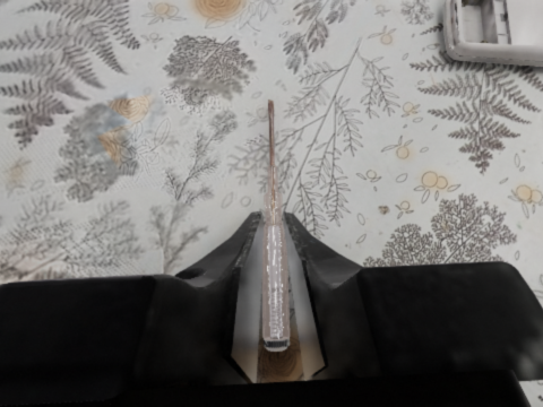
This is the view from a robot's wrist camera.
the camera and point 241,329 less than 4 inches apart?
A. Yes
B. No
A
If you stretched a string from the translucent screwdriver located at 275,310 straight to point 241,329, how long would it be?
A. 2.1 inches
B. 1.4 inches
A
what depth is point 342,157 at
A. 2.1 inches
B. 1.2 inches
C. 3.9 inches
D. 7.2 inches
D
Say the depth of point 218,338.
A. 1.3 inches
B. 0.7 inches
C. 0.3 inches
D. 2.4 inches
D
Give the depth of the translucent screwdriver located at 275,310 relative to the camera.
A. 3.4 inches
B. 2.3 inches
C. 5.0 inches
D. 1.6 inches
C
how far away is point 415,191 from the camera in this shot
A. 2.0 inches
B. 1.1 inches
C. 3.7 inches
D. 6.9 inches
D
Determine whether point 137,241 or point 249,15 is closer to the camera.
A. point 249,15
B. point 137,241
B
